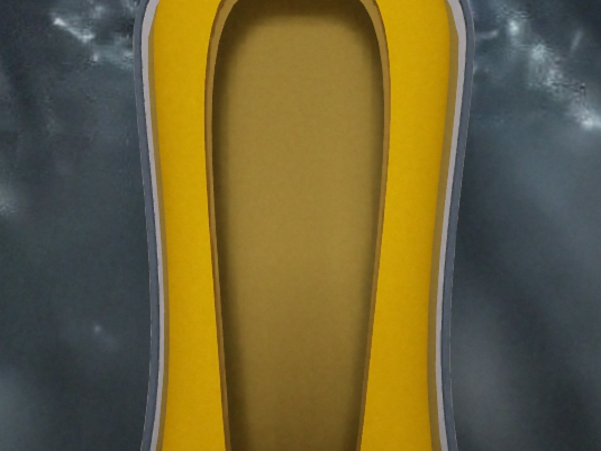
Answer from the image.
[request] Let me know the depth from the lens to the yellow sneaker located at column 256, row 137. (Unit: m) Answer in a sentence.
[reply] Measured from the camera, the yellow sneaker located at column 256, row 137 is 0.172 meters away.
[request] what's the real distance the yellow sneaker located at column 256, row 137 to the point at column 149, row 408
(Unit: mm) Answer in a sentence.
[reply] Going straight from the yellow sneaker located at column 256, row 137 to the point at column 149, row 408 covers 55 millimeters.
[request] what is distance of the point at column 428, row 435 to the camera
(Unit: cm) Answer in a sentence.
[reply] In camera coordinates, the point at column 428, row 435 has a depth of 14.8 centimeters.
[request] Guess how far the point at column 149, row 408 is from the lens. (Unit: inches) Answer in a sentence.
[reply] In this image, the depth of the point at column 149, row 408 is roughly 6.4 inches.
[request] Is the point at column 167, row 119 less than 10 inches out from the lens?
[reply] Yep.
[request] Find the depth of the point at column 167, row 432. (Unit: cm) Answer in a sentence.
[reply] From the viewpoint of this photo, the point at column 167, row 432 is 14.7 centimeters away.
